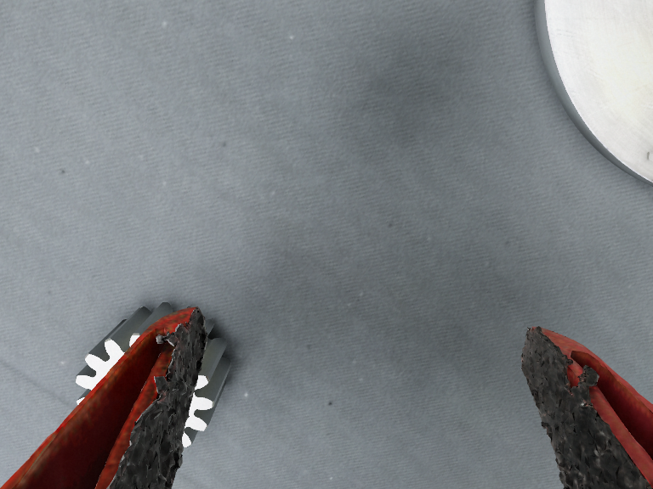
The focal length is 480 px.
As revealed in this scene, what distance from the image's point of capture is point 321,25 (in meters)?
0.140

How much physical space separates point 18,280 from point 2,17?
83 millimetres

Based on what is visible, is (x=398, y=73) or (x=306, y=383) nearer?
(x=398, y=73)

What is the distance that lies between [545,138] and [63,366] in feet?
0.591

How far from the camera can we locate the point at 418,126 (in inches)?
5.77

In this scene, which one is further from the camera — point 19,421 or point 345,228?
point 19,421

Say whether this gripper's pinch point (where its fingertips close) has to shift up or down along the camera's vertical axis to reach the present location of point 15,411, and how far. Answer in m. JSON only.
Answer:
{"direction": "down", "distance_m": 0.040}

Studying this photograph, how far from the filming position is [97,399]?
0.070 metres

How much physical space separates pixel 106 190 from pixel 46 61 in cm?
4.1

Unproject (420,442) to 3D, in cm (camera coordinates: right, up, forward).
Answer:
(3.5, -7.3, 17.6)

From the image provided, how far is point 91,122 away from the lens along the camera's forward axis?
5.85 inches

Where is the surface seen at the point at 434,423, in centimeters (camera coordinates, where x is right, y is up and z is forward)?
(3.9, -6.5, 17.4)

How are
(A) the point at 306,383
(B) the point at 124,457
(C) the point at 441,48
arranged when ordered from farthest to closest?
(A) the point at 306,383 → (C) the point at 441,48 → (B) the point at 124,457

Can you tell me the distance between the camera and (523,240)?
0.509 feet

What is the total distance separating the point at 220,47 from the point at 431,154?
0.234 ft

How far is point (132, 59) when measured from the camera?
14.4 cm

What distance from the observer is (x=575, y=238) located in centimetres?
15.5

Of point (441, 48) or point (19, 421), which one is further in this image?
point (19, 421)

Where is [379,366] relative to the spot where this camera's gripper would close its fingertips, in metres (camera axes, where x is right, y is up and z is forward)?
(0.010, -0.022, 0.065)

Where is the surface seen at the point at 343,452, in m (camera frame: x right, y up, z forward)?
(0.006, -0.078, 0.178)

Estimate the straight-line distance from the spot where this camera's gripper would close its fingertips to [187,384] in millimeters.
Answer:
38

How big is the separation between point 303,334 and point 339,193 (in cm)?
5.0

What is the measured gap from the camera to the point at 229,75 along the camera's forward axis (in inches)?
5.67

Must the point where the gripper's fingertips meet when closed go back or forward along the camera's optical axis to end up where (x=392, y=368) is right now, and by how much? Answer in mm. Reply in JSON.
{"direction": "forward", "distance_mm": 66}

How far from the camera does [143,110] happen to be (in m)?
0.147

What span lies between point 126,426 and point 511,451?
0.156 metres

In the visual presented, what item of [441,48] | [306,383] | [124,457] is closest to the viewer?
[124,457]
